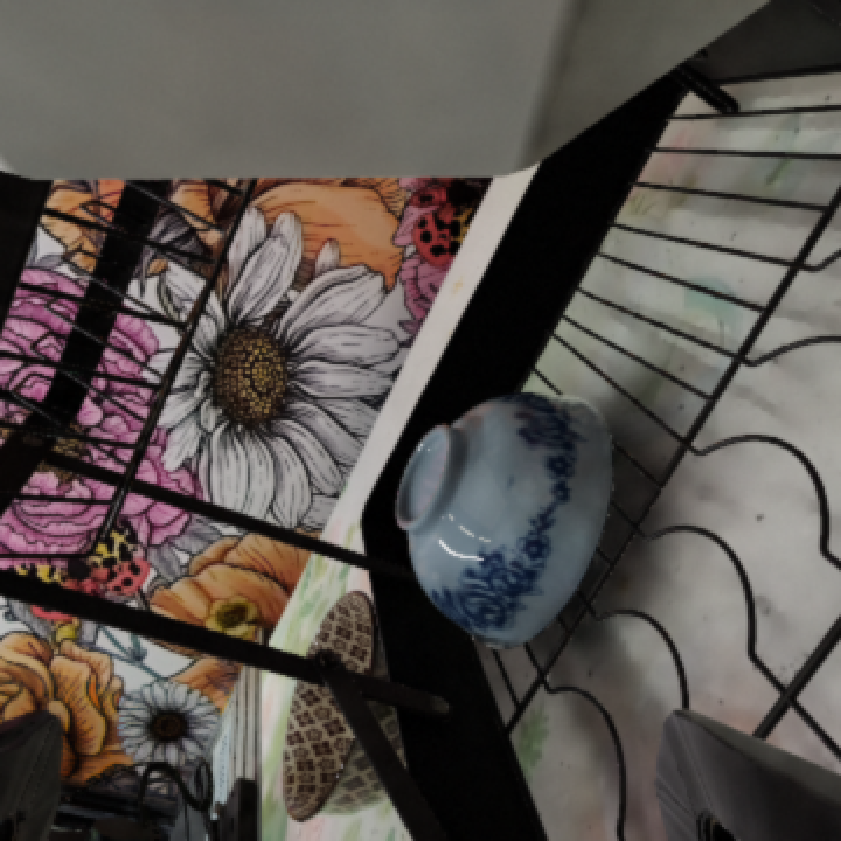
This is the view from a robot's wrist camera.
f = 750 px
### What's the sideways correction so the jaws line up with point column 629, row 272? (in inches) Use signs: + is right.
+5.2

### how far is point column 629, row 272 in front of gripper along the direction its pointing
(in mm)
317

